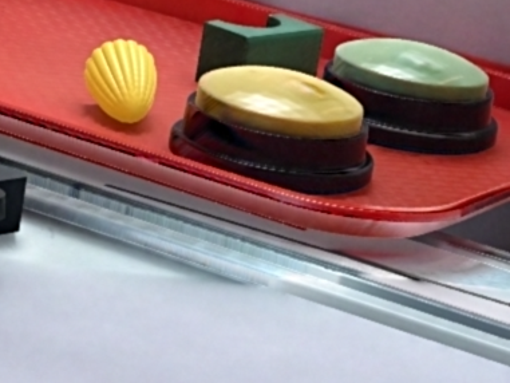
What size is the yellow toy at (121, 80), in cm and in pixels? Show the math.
Real size ≈ 3.3 cm
Edge pixels: (98, 104), (149, 53)
Apparent size = √((149 - 98)² + (104 - 53)²) = 72 px
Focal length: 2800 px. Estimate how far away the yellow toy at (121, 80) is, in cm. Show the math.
Distance = focal length × real size / apparent size = 2800 × 3.3 / 72 = 128.3 cm
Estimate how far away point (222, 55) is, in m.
1.337
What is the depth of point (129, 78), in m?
1.251
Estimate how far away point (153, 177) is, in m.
1.185
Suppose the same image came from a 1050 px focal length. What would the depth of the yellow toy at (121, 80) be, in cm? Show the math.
Distance = focal length × real size / apparent size = 1050 × 3.3 / 72 = 48.1 cm
